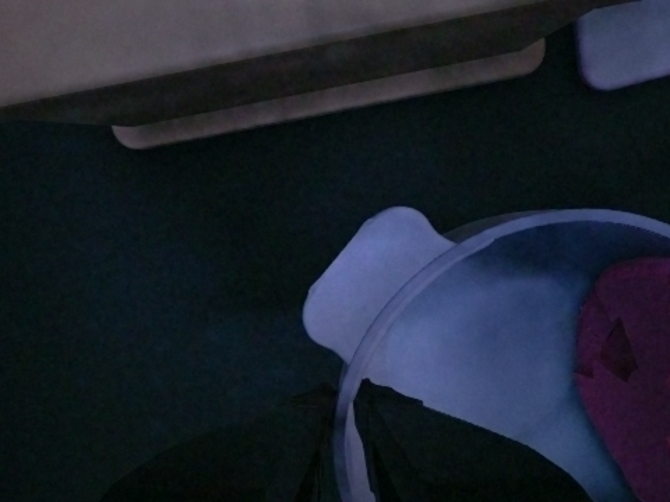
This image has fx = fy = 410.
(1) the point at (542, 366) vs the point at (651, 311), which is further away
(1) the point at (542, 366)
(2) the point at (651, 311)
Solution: (1)
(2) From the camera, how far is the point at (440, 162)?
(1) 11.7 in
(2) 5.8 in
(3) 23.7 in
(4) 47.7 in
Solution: (2)
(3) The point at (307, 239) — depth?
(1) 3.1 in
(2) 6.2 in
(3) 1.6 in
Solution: (2)
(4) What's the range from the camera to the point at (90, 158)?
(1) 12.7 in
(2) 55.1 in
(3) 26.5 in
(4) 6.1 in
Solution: (4)
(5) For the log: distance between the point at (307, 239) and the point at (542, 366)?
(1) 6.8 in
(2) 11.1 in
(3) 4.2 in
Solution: (3)
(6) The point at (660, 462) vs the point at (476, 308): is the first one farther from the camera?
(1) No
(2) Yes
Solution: (1)
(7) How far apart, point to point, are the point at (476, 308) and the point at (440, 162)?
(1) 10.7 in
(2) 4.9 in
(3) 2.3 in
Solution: (3)
